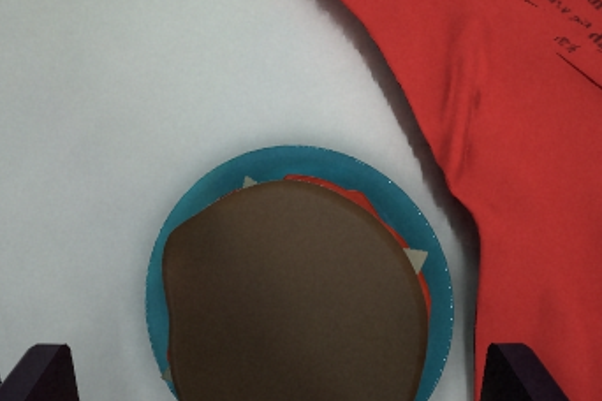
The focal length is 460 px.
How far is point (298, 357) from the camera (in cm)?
10.8
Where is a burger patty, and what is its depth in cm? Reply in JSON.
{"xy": [266, 259], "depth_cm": 11.3}
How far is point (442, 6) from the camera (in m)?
0.160
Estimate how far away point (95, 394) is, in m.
0.162
